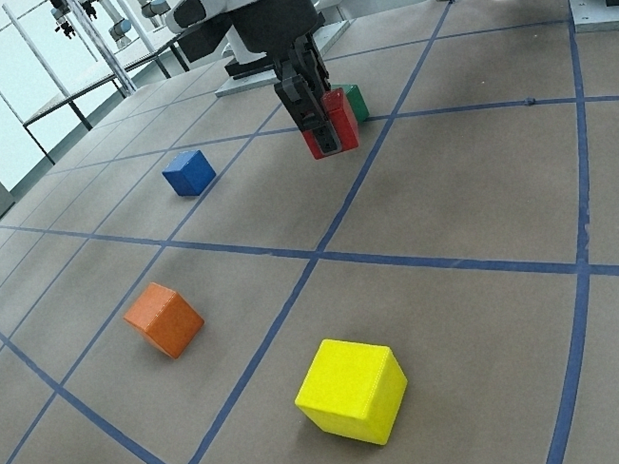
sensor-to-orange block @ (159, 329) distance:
38.2 cm
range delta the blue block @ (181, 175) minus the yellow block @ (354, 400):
36.2 cm
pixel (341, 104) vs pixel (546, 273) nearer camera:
pixel (546, 273)
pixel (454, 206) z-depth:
39.2 cm
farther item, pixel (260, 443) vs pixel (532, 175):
pixel (532, 175)
